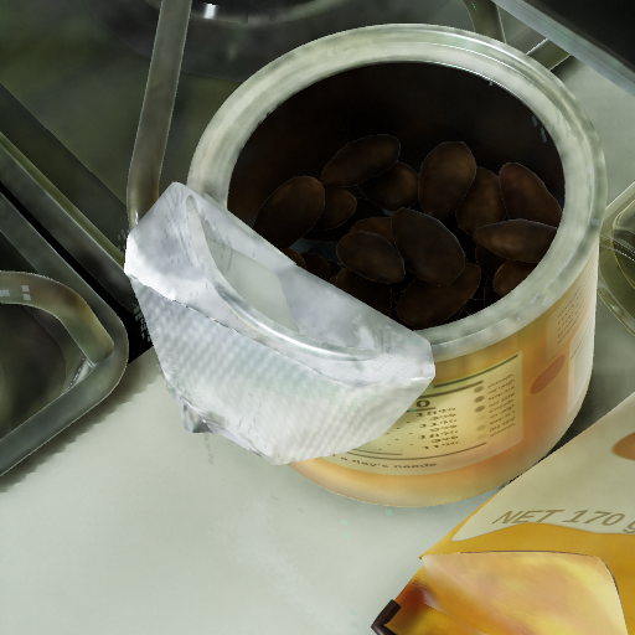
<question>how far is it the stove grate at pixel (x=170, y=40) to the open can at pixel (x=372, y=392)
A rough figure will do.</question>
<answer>I get 5 inches.</answer>
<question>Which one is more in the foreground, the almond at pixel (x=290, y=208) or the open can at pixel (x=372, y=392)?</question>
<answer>The open can is closer.</answer>
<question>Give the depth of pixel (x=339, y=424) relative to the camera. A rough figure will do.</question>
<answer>15 inches.</answer>
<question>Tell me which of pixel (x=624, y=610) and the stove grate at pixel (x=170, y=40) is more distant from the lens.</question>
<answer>The farther one is the stove grate at pixel (x=170, y=40).</answer>
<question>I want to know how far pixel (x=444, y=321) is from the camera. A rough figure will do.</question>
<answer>I'd estimate 17 inches.</answer>
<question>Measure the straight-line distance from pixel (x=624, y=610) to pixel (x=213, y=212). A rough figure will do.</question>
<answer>It comes to 5 inches.</answer>
